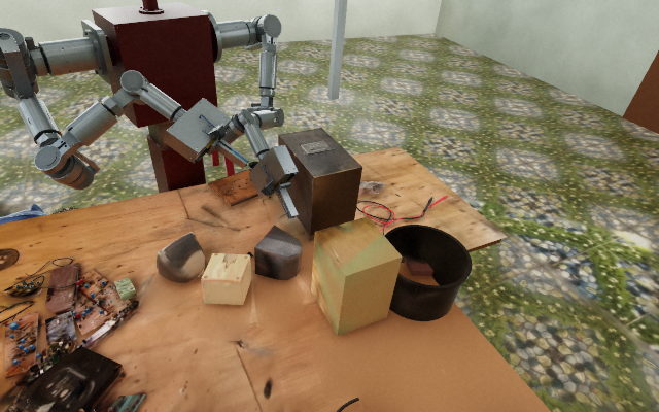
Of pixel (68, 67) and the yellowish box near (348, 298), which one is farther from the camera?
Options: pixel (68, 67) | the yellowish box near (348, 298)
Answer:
pixel (68, 67)
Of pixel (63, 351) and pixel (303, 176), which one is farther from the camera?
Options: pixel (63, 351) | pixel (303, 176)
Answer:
pixel (303, 176)
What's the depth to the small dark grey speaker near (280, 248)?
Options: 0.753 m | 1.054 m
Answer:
1.054 m
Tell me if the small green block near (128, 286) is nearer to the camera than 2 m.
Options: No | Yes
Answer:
Yes
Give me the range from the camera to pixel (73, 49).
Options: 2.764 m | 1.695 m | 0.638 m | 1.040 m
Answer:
1.040 m
